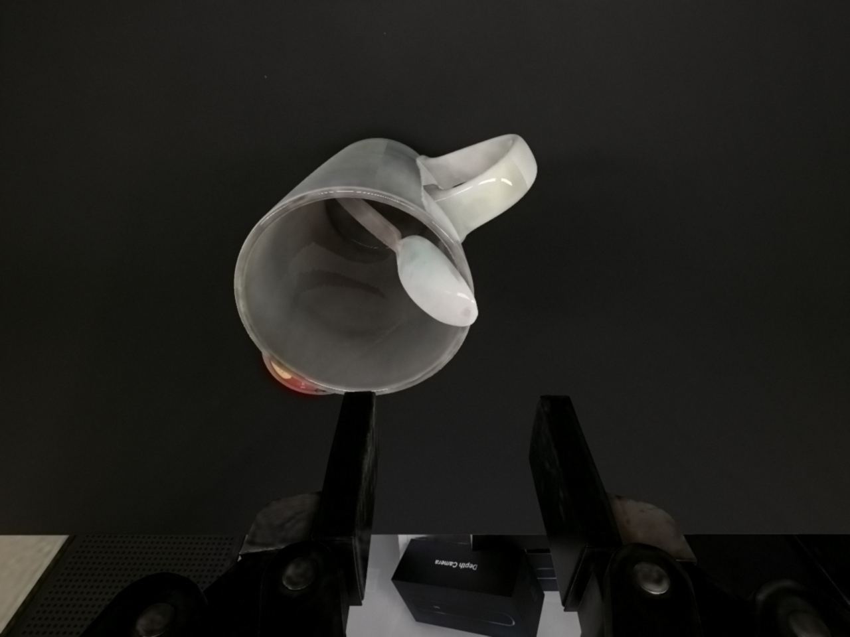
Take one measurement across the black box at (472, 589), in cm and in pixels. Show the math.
Real size ≈ 23.0 cm
Opposite edges: (391, 580), (544, 597)
Apparent size = sqrt((544 - 391)^2 + (597 - 580)^2) = 154 px
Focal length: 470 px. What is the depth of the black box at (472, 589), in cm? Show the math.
Depth = focal length * real size / apparent size = 470 * 23.0 / 154 = 70.2 cm
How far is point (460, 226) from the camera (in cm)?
17.7
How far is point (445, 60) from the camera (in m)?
0.24
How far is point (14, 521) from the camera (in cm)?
42.6
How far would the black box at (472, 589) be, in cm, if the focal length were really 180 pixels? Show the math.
Depth = focal length * real size / apparent size = 180 * 23.0 / 154 = 26.9 cm
